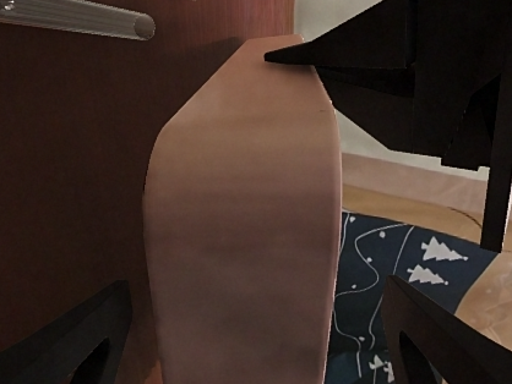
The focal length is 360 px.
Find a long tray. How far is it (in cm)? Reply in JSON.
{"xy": [256, 341], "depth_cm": 8.6}
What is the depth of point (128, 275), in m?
0.193
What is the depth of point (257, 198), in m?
0.074
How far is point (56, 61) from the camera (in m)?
0.134
